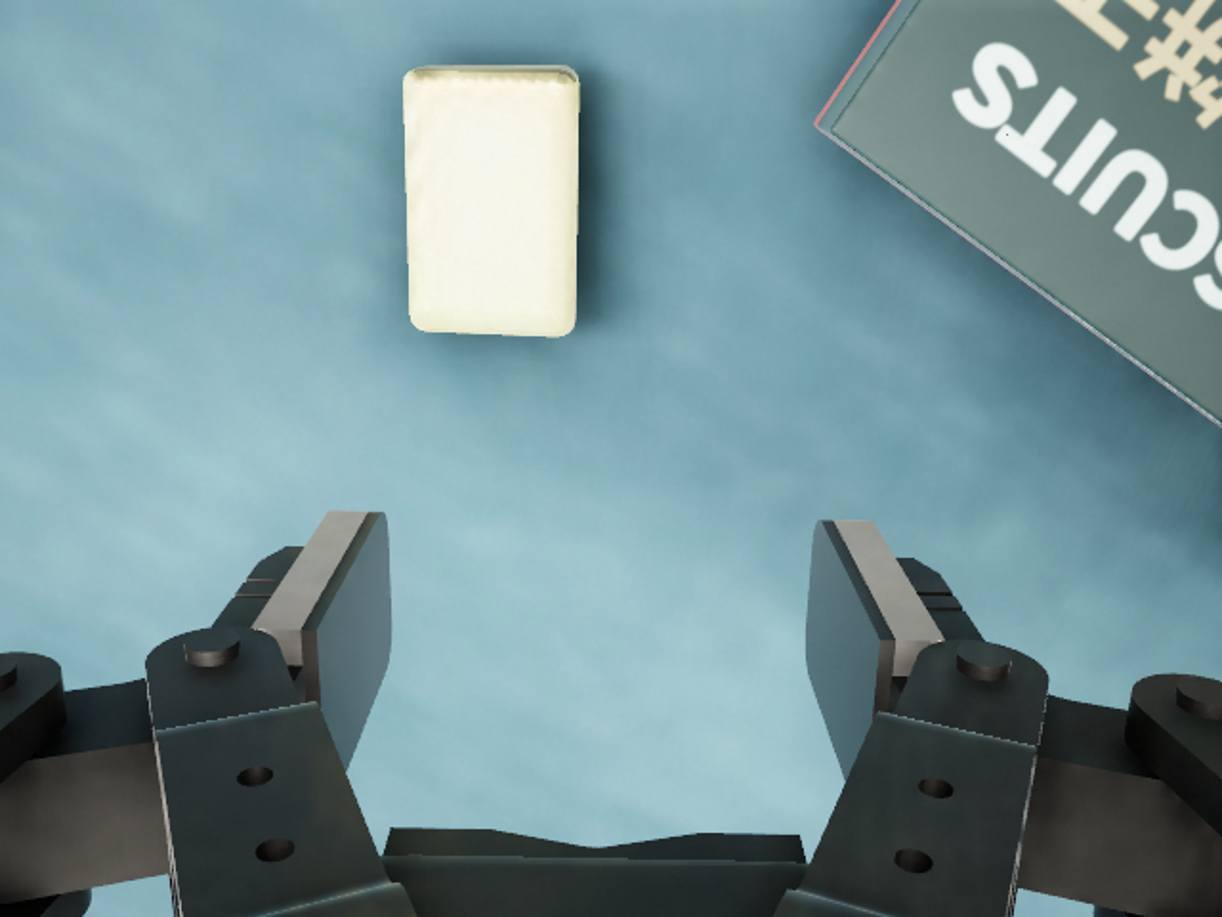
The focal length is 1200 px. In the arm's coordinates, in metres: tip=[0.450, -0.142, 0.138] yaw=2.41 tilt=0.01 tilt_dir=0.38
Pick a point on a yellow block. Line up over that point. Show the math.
Yellow block: pixel (501, 184)
Going straight down, the gripper lands at: (604, 450)
Offset right in the picture ≈ -0.016 m
Offset up in the picture ≈ 0.048 m
Picture right, in the arm's axes = (cos(yaw), sin(yaw)) = (cos(2.41), sin(2.41)) = (-0.744, 0.668)
Picture up, in the arm's axes = (-sin(yaw), cos(yaw)) = (-0.668, -0.744)
Move = offset right × picture right + offset up × picture up = -0.016 × (-0.744, 0.668) + 0.048 × (-0.668, -0.744) = (-0.020, -0.046) m
Target = tip + move = (0.450, -0.142) + (-0.020, -0.046) = (0.430, -0.188) m
Distance to move = √((-0.020)² + (-0.046)²) = 0.050 m
Lined up before moving (within 0.02 m)? 0.050 ≥ 0.02, so no
